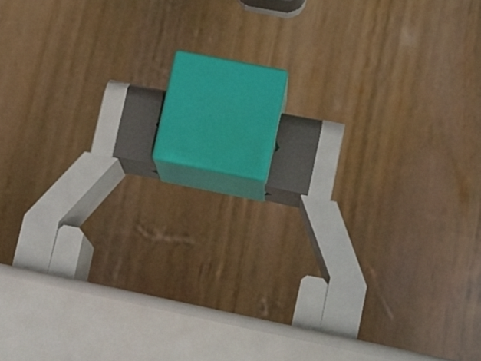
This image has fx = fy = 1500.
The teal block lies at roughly 13 inches from the camera.
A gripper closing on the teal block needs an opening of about 1 inch.
